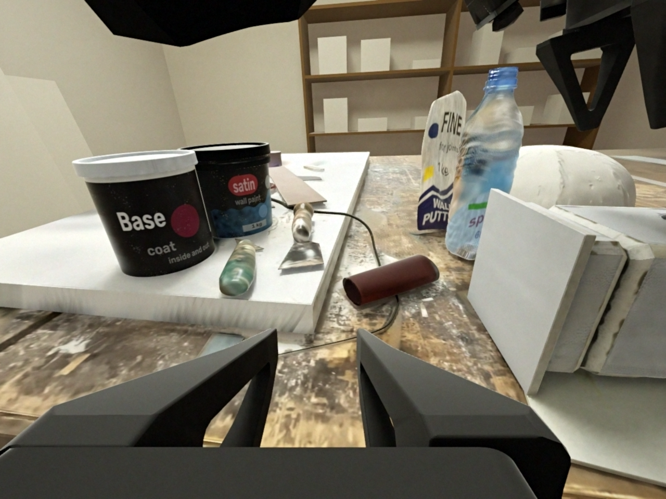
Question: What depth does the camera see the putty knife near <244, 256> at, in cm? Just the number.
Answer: 29.6

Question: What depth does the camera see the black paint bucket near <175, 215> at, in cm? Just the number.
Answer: 29.5

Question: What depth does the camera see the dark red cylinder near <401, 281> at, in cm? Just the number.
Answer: 30.3

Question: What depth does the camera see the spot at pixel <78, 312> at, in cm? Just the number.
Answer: 30.6

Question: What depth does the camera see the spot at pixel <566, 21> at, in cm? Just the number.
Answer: 19.4

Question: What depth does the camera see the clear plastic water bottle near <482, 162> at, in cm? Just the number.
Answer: 32.7

